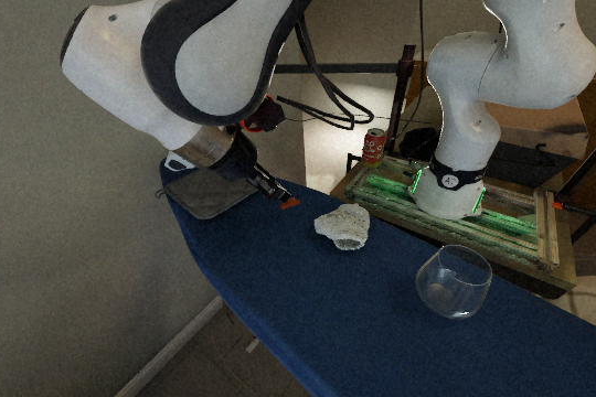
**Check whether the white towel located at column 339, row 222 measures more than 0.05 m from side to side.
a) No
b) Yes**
b

